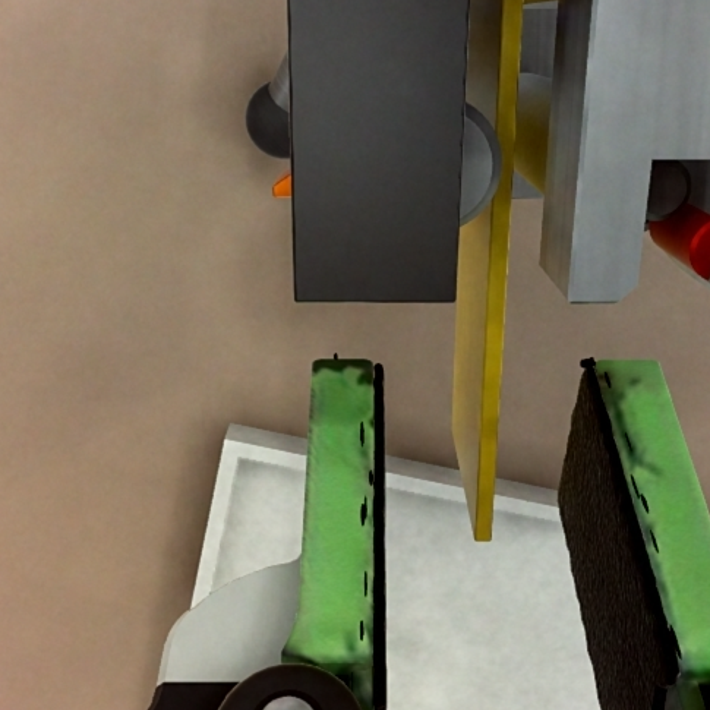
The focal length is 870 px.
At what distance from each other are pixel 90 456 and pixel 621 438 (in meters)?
0.224

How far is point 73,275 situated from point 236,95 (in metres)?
0.073

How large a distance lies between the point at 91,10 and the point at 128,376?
106 millimetres

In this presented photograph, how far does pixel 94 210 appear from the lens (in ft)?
0.833

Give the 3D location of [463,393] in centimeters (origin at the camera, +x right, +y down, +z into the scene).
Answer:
(1.4, 0.5, 11.2)

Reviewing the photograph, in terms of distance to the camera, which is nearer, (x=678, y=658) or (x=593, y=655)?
(x=678, y=658)

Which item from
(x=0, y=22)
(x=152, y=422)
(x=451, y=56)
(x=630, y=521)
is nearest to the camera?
(x=451, y=56)

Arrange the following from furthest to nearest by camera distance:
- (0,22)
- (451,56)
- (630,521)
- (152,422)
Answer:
(152,422) > (0,22) > (630,521) > (451,56)

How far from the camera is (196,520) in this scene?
0.954ft

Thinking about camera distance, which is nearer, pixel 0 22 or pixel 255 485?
pixel 0 22

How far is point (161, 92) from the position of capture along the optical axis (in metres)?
0.243

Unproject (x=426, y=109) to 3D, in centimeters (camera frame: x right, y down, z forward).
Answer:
(0.5, -1.7, 6.2)

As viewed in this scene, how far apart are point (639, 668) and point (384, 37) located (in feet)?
0.191

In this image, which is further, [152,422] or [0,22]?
[152,422]

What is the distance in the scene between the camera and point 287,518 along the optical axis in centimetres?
28.6

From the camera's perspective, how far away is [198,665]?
0.246 feet

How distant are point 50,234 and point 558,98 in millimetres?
216

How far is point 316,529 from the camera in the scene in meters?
0.082

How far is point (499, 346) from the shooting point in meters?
0.092

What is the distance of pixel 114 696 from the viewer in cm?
31.6

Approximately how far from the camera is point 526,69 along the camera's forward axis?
12.1cm

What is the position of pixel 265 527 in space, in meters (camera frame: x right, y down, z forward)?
(-0.029, 0.057, 0.287)

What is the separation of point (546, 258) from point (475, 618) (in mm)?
249
